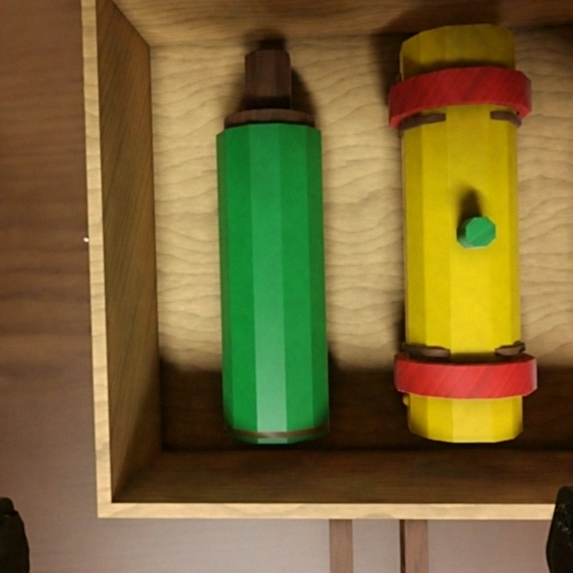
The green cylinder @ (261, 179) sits 16.5 centimetres from the gripper's fingertips.
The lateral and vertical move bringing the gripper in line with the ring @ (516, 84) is 8.4 centimetres right and 4.5 centimetres up.
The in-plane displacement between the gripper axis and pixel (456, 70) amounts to 6.2 centimetres right and 5.0 centimetres up.
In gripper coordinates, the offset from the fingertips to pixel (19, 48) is 11.8 centimetres left, 5.3 centimetres up and 24.2 centimetres forward.
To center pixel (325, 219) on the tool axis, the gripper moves 2.0 centimetres right and 1.4 centimetres down.
